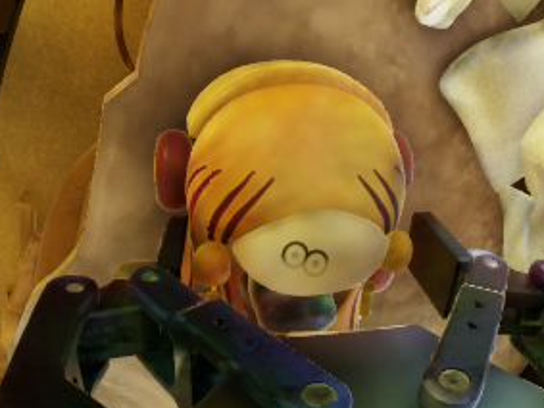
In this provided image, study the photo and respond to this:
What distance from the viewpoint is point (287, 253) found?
0.444 feet

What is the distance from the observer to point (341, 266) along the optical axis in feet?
0.450

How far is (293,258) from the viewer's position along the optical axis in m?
0.135

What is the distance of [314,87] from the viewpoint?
0.489 feet

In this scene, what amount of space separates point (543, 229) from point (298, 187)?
14.0 cm

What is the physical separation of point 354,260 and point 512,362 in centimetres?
23.6

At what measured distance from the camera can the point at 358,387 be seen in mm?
87

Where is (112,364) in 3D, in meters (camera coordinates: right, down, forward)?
(-0.080, 0.086, 0.229)

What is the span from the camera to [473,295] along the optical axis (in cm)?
10.5

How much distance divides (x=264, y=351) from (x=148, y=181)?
0.392 ft

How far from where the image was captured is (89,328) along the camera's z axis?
0.355 feet

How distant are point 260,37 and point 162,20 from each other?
0.038 m

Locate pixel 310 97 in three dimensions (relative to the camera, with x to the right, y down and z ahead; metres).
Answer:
(0.012, -0.033, 0.143)

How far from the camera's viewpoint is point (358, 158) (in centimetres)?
14.3

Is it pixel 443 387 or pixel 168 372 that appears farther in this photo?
pixel 168 372
